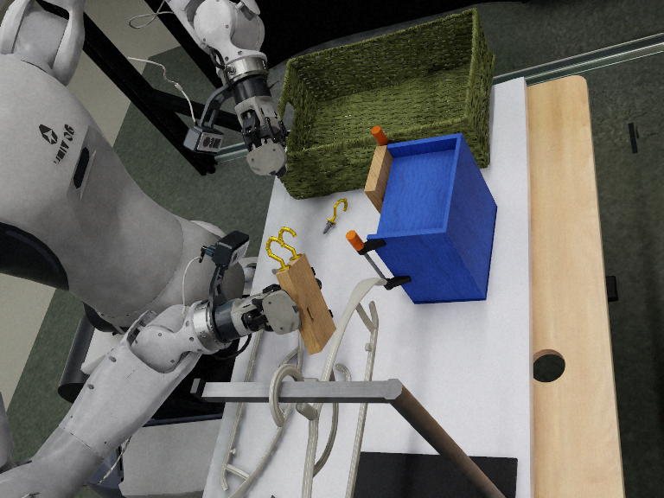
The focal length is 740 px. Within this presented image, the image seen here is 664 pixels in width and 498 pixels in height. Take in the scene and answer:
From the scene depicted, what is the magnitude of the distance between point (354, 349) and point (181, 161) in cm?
187.5

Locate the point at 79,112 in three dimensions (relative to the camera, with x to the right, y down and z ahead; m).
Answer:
(-0.381, -0.206, 1.115)

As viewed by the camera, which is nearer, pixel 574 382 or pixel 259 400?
pixel 259 400

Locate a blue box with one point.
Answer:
(434,178)

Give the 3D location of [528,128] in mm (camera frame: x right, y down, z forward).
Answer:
(335, -205, 1257)

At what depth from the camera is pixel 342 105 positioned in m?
1.477

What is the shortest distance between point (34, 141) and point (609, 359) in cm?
83.7

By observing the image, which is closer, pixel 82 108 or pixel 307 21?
pixel 82 108

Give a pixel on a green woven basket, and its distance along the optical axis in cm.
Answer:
[350,177], 130.7 cm

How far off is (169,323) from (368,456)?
0.351m

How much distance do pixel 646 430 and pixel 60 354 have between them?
74.21 inches

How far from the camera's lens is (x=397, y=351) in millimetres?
1107

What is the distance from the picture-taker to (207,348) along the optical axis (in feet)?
3.570

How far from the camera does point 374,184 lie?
1.063 meters

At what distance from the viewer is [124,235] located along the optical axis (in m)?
1.205

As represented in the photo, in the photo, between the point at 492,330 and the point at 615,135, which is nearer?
the point at 492,330

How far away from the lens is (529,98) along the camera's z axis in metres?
1.294

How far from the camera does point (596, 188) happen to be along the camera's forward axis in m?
1.129

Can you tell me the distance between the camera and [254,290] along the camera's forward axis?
1.315 metres
